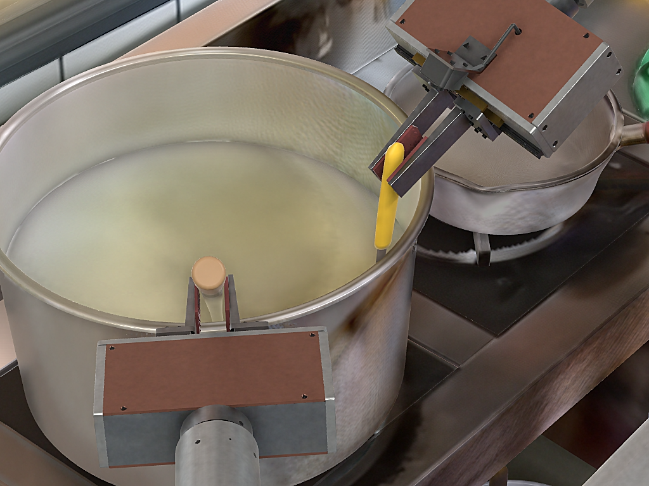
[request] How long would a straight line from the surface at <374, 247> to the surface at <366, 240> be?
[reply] The straight-line distance between the surface at <374, 247> and the surface at <366, 240> is 0.01 m.
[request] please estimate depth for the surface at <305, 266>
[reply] In camera coordinates, the surface at <305, 266> has a depth of 1.65 m.
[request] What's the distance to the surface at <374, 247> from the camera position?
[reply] The surface at <374, 247> lies at roughly 1.67 m from the camera.
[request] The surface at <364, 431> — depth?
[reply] The scene depth at the surface at <364, 431> is 1.63 m.
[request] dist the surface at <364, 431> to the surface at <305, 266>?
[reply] The real-world distance between the surface at <364, 431> and the surface at <305, 266> is approximately 0.14 m.
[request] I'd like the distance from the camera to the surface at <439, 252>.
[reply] In camera coordinates, the surface at <439, 252> has a depth of 1.87 m.
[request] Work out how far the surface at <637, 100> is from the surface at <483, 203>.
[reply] The vector from the surface at <637, 100> to the surface at <483, 203> has a length of 0.32 m.
